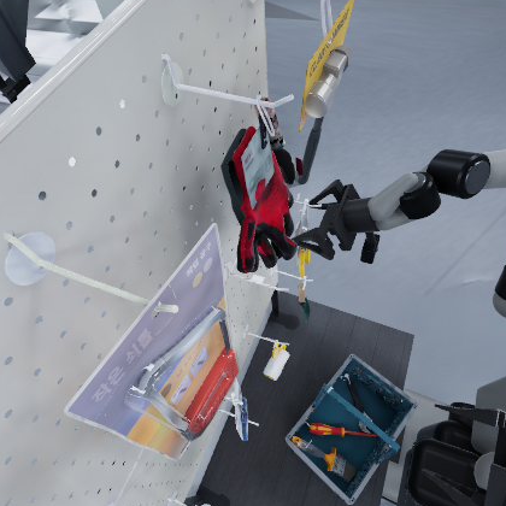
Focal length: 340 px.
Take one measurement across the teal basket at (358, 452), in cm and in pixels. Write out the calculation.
True span: about 30.2 cm
Edge pixels: (314, 471), (391, 382)
Apparent span = sqrt((391 - 314)^2 + (471 - 382)^2) = 118 px
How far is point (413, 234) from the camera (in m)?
2.27
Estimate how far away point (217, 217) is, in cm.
44.9
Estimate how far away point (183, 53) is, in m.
0.28
